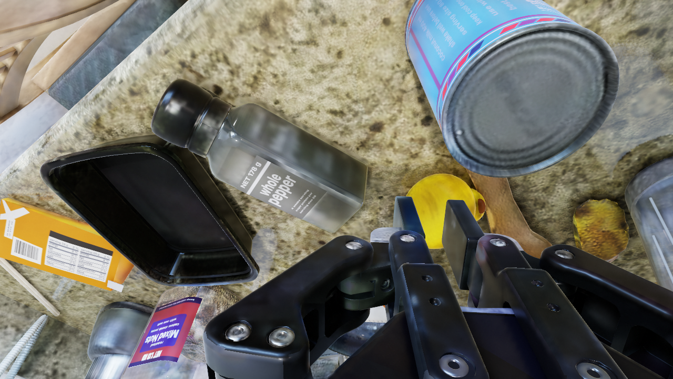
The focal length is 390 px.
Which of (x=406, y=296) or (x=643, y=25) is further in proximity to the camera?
(x=643, y=25)

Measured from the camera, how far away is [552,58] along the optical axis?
0.160m

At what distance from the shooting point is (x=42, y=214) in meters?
0.466

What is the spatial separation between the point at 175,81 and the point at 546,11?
0.245 meters

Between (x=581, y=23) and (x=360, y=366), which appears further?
(x=581, y=23)

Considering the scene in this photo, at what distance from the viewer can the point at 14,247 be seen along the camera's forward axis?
18.41 inches

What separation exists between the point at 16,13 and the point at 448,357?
486mm

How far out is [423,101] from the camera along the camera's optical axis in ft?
1.008

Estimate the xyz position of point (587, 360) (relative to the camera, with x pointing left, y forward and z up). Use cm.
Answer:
(-4.8, 7.4, -3.3)

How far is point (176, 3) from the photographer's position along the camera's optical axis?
0.636 m

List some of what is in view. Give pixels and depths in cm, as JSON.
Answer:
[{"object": "blue container", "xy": [499, 77], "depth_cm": 16.5}, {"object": "spice bottle", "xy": [284, 168], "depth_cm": 30.1}]

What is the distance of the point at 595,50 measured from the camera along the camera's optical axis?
0.522 ft

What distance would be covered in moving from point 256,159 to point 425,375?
24.4 centimetres

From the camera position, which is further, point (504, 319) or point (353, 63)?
point (353, 63)

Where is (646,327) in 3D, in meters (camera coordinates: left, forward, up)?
(-0.079, 0.099, -0.035)

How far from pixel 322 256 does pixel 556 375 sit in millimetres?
64

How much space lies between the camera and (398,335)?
0.293 feet

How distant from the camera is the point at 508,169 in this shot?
198 mm
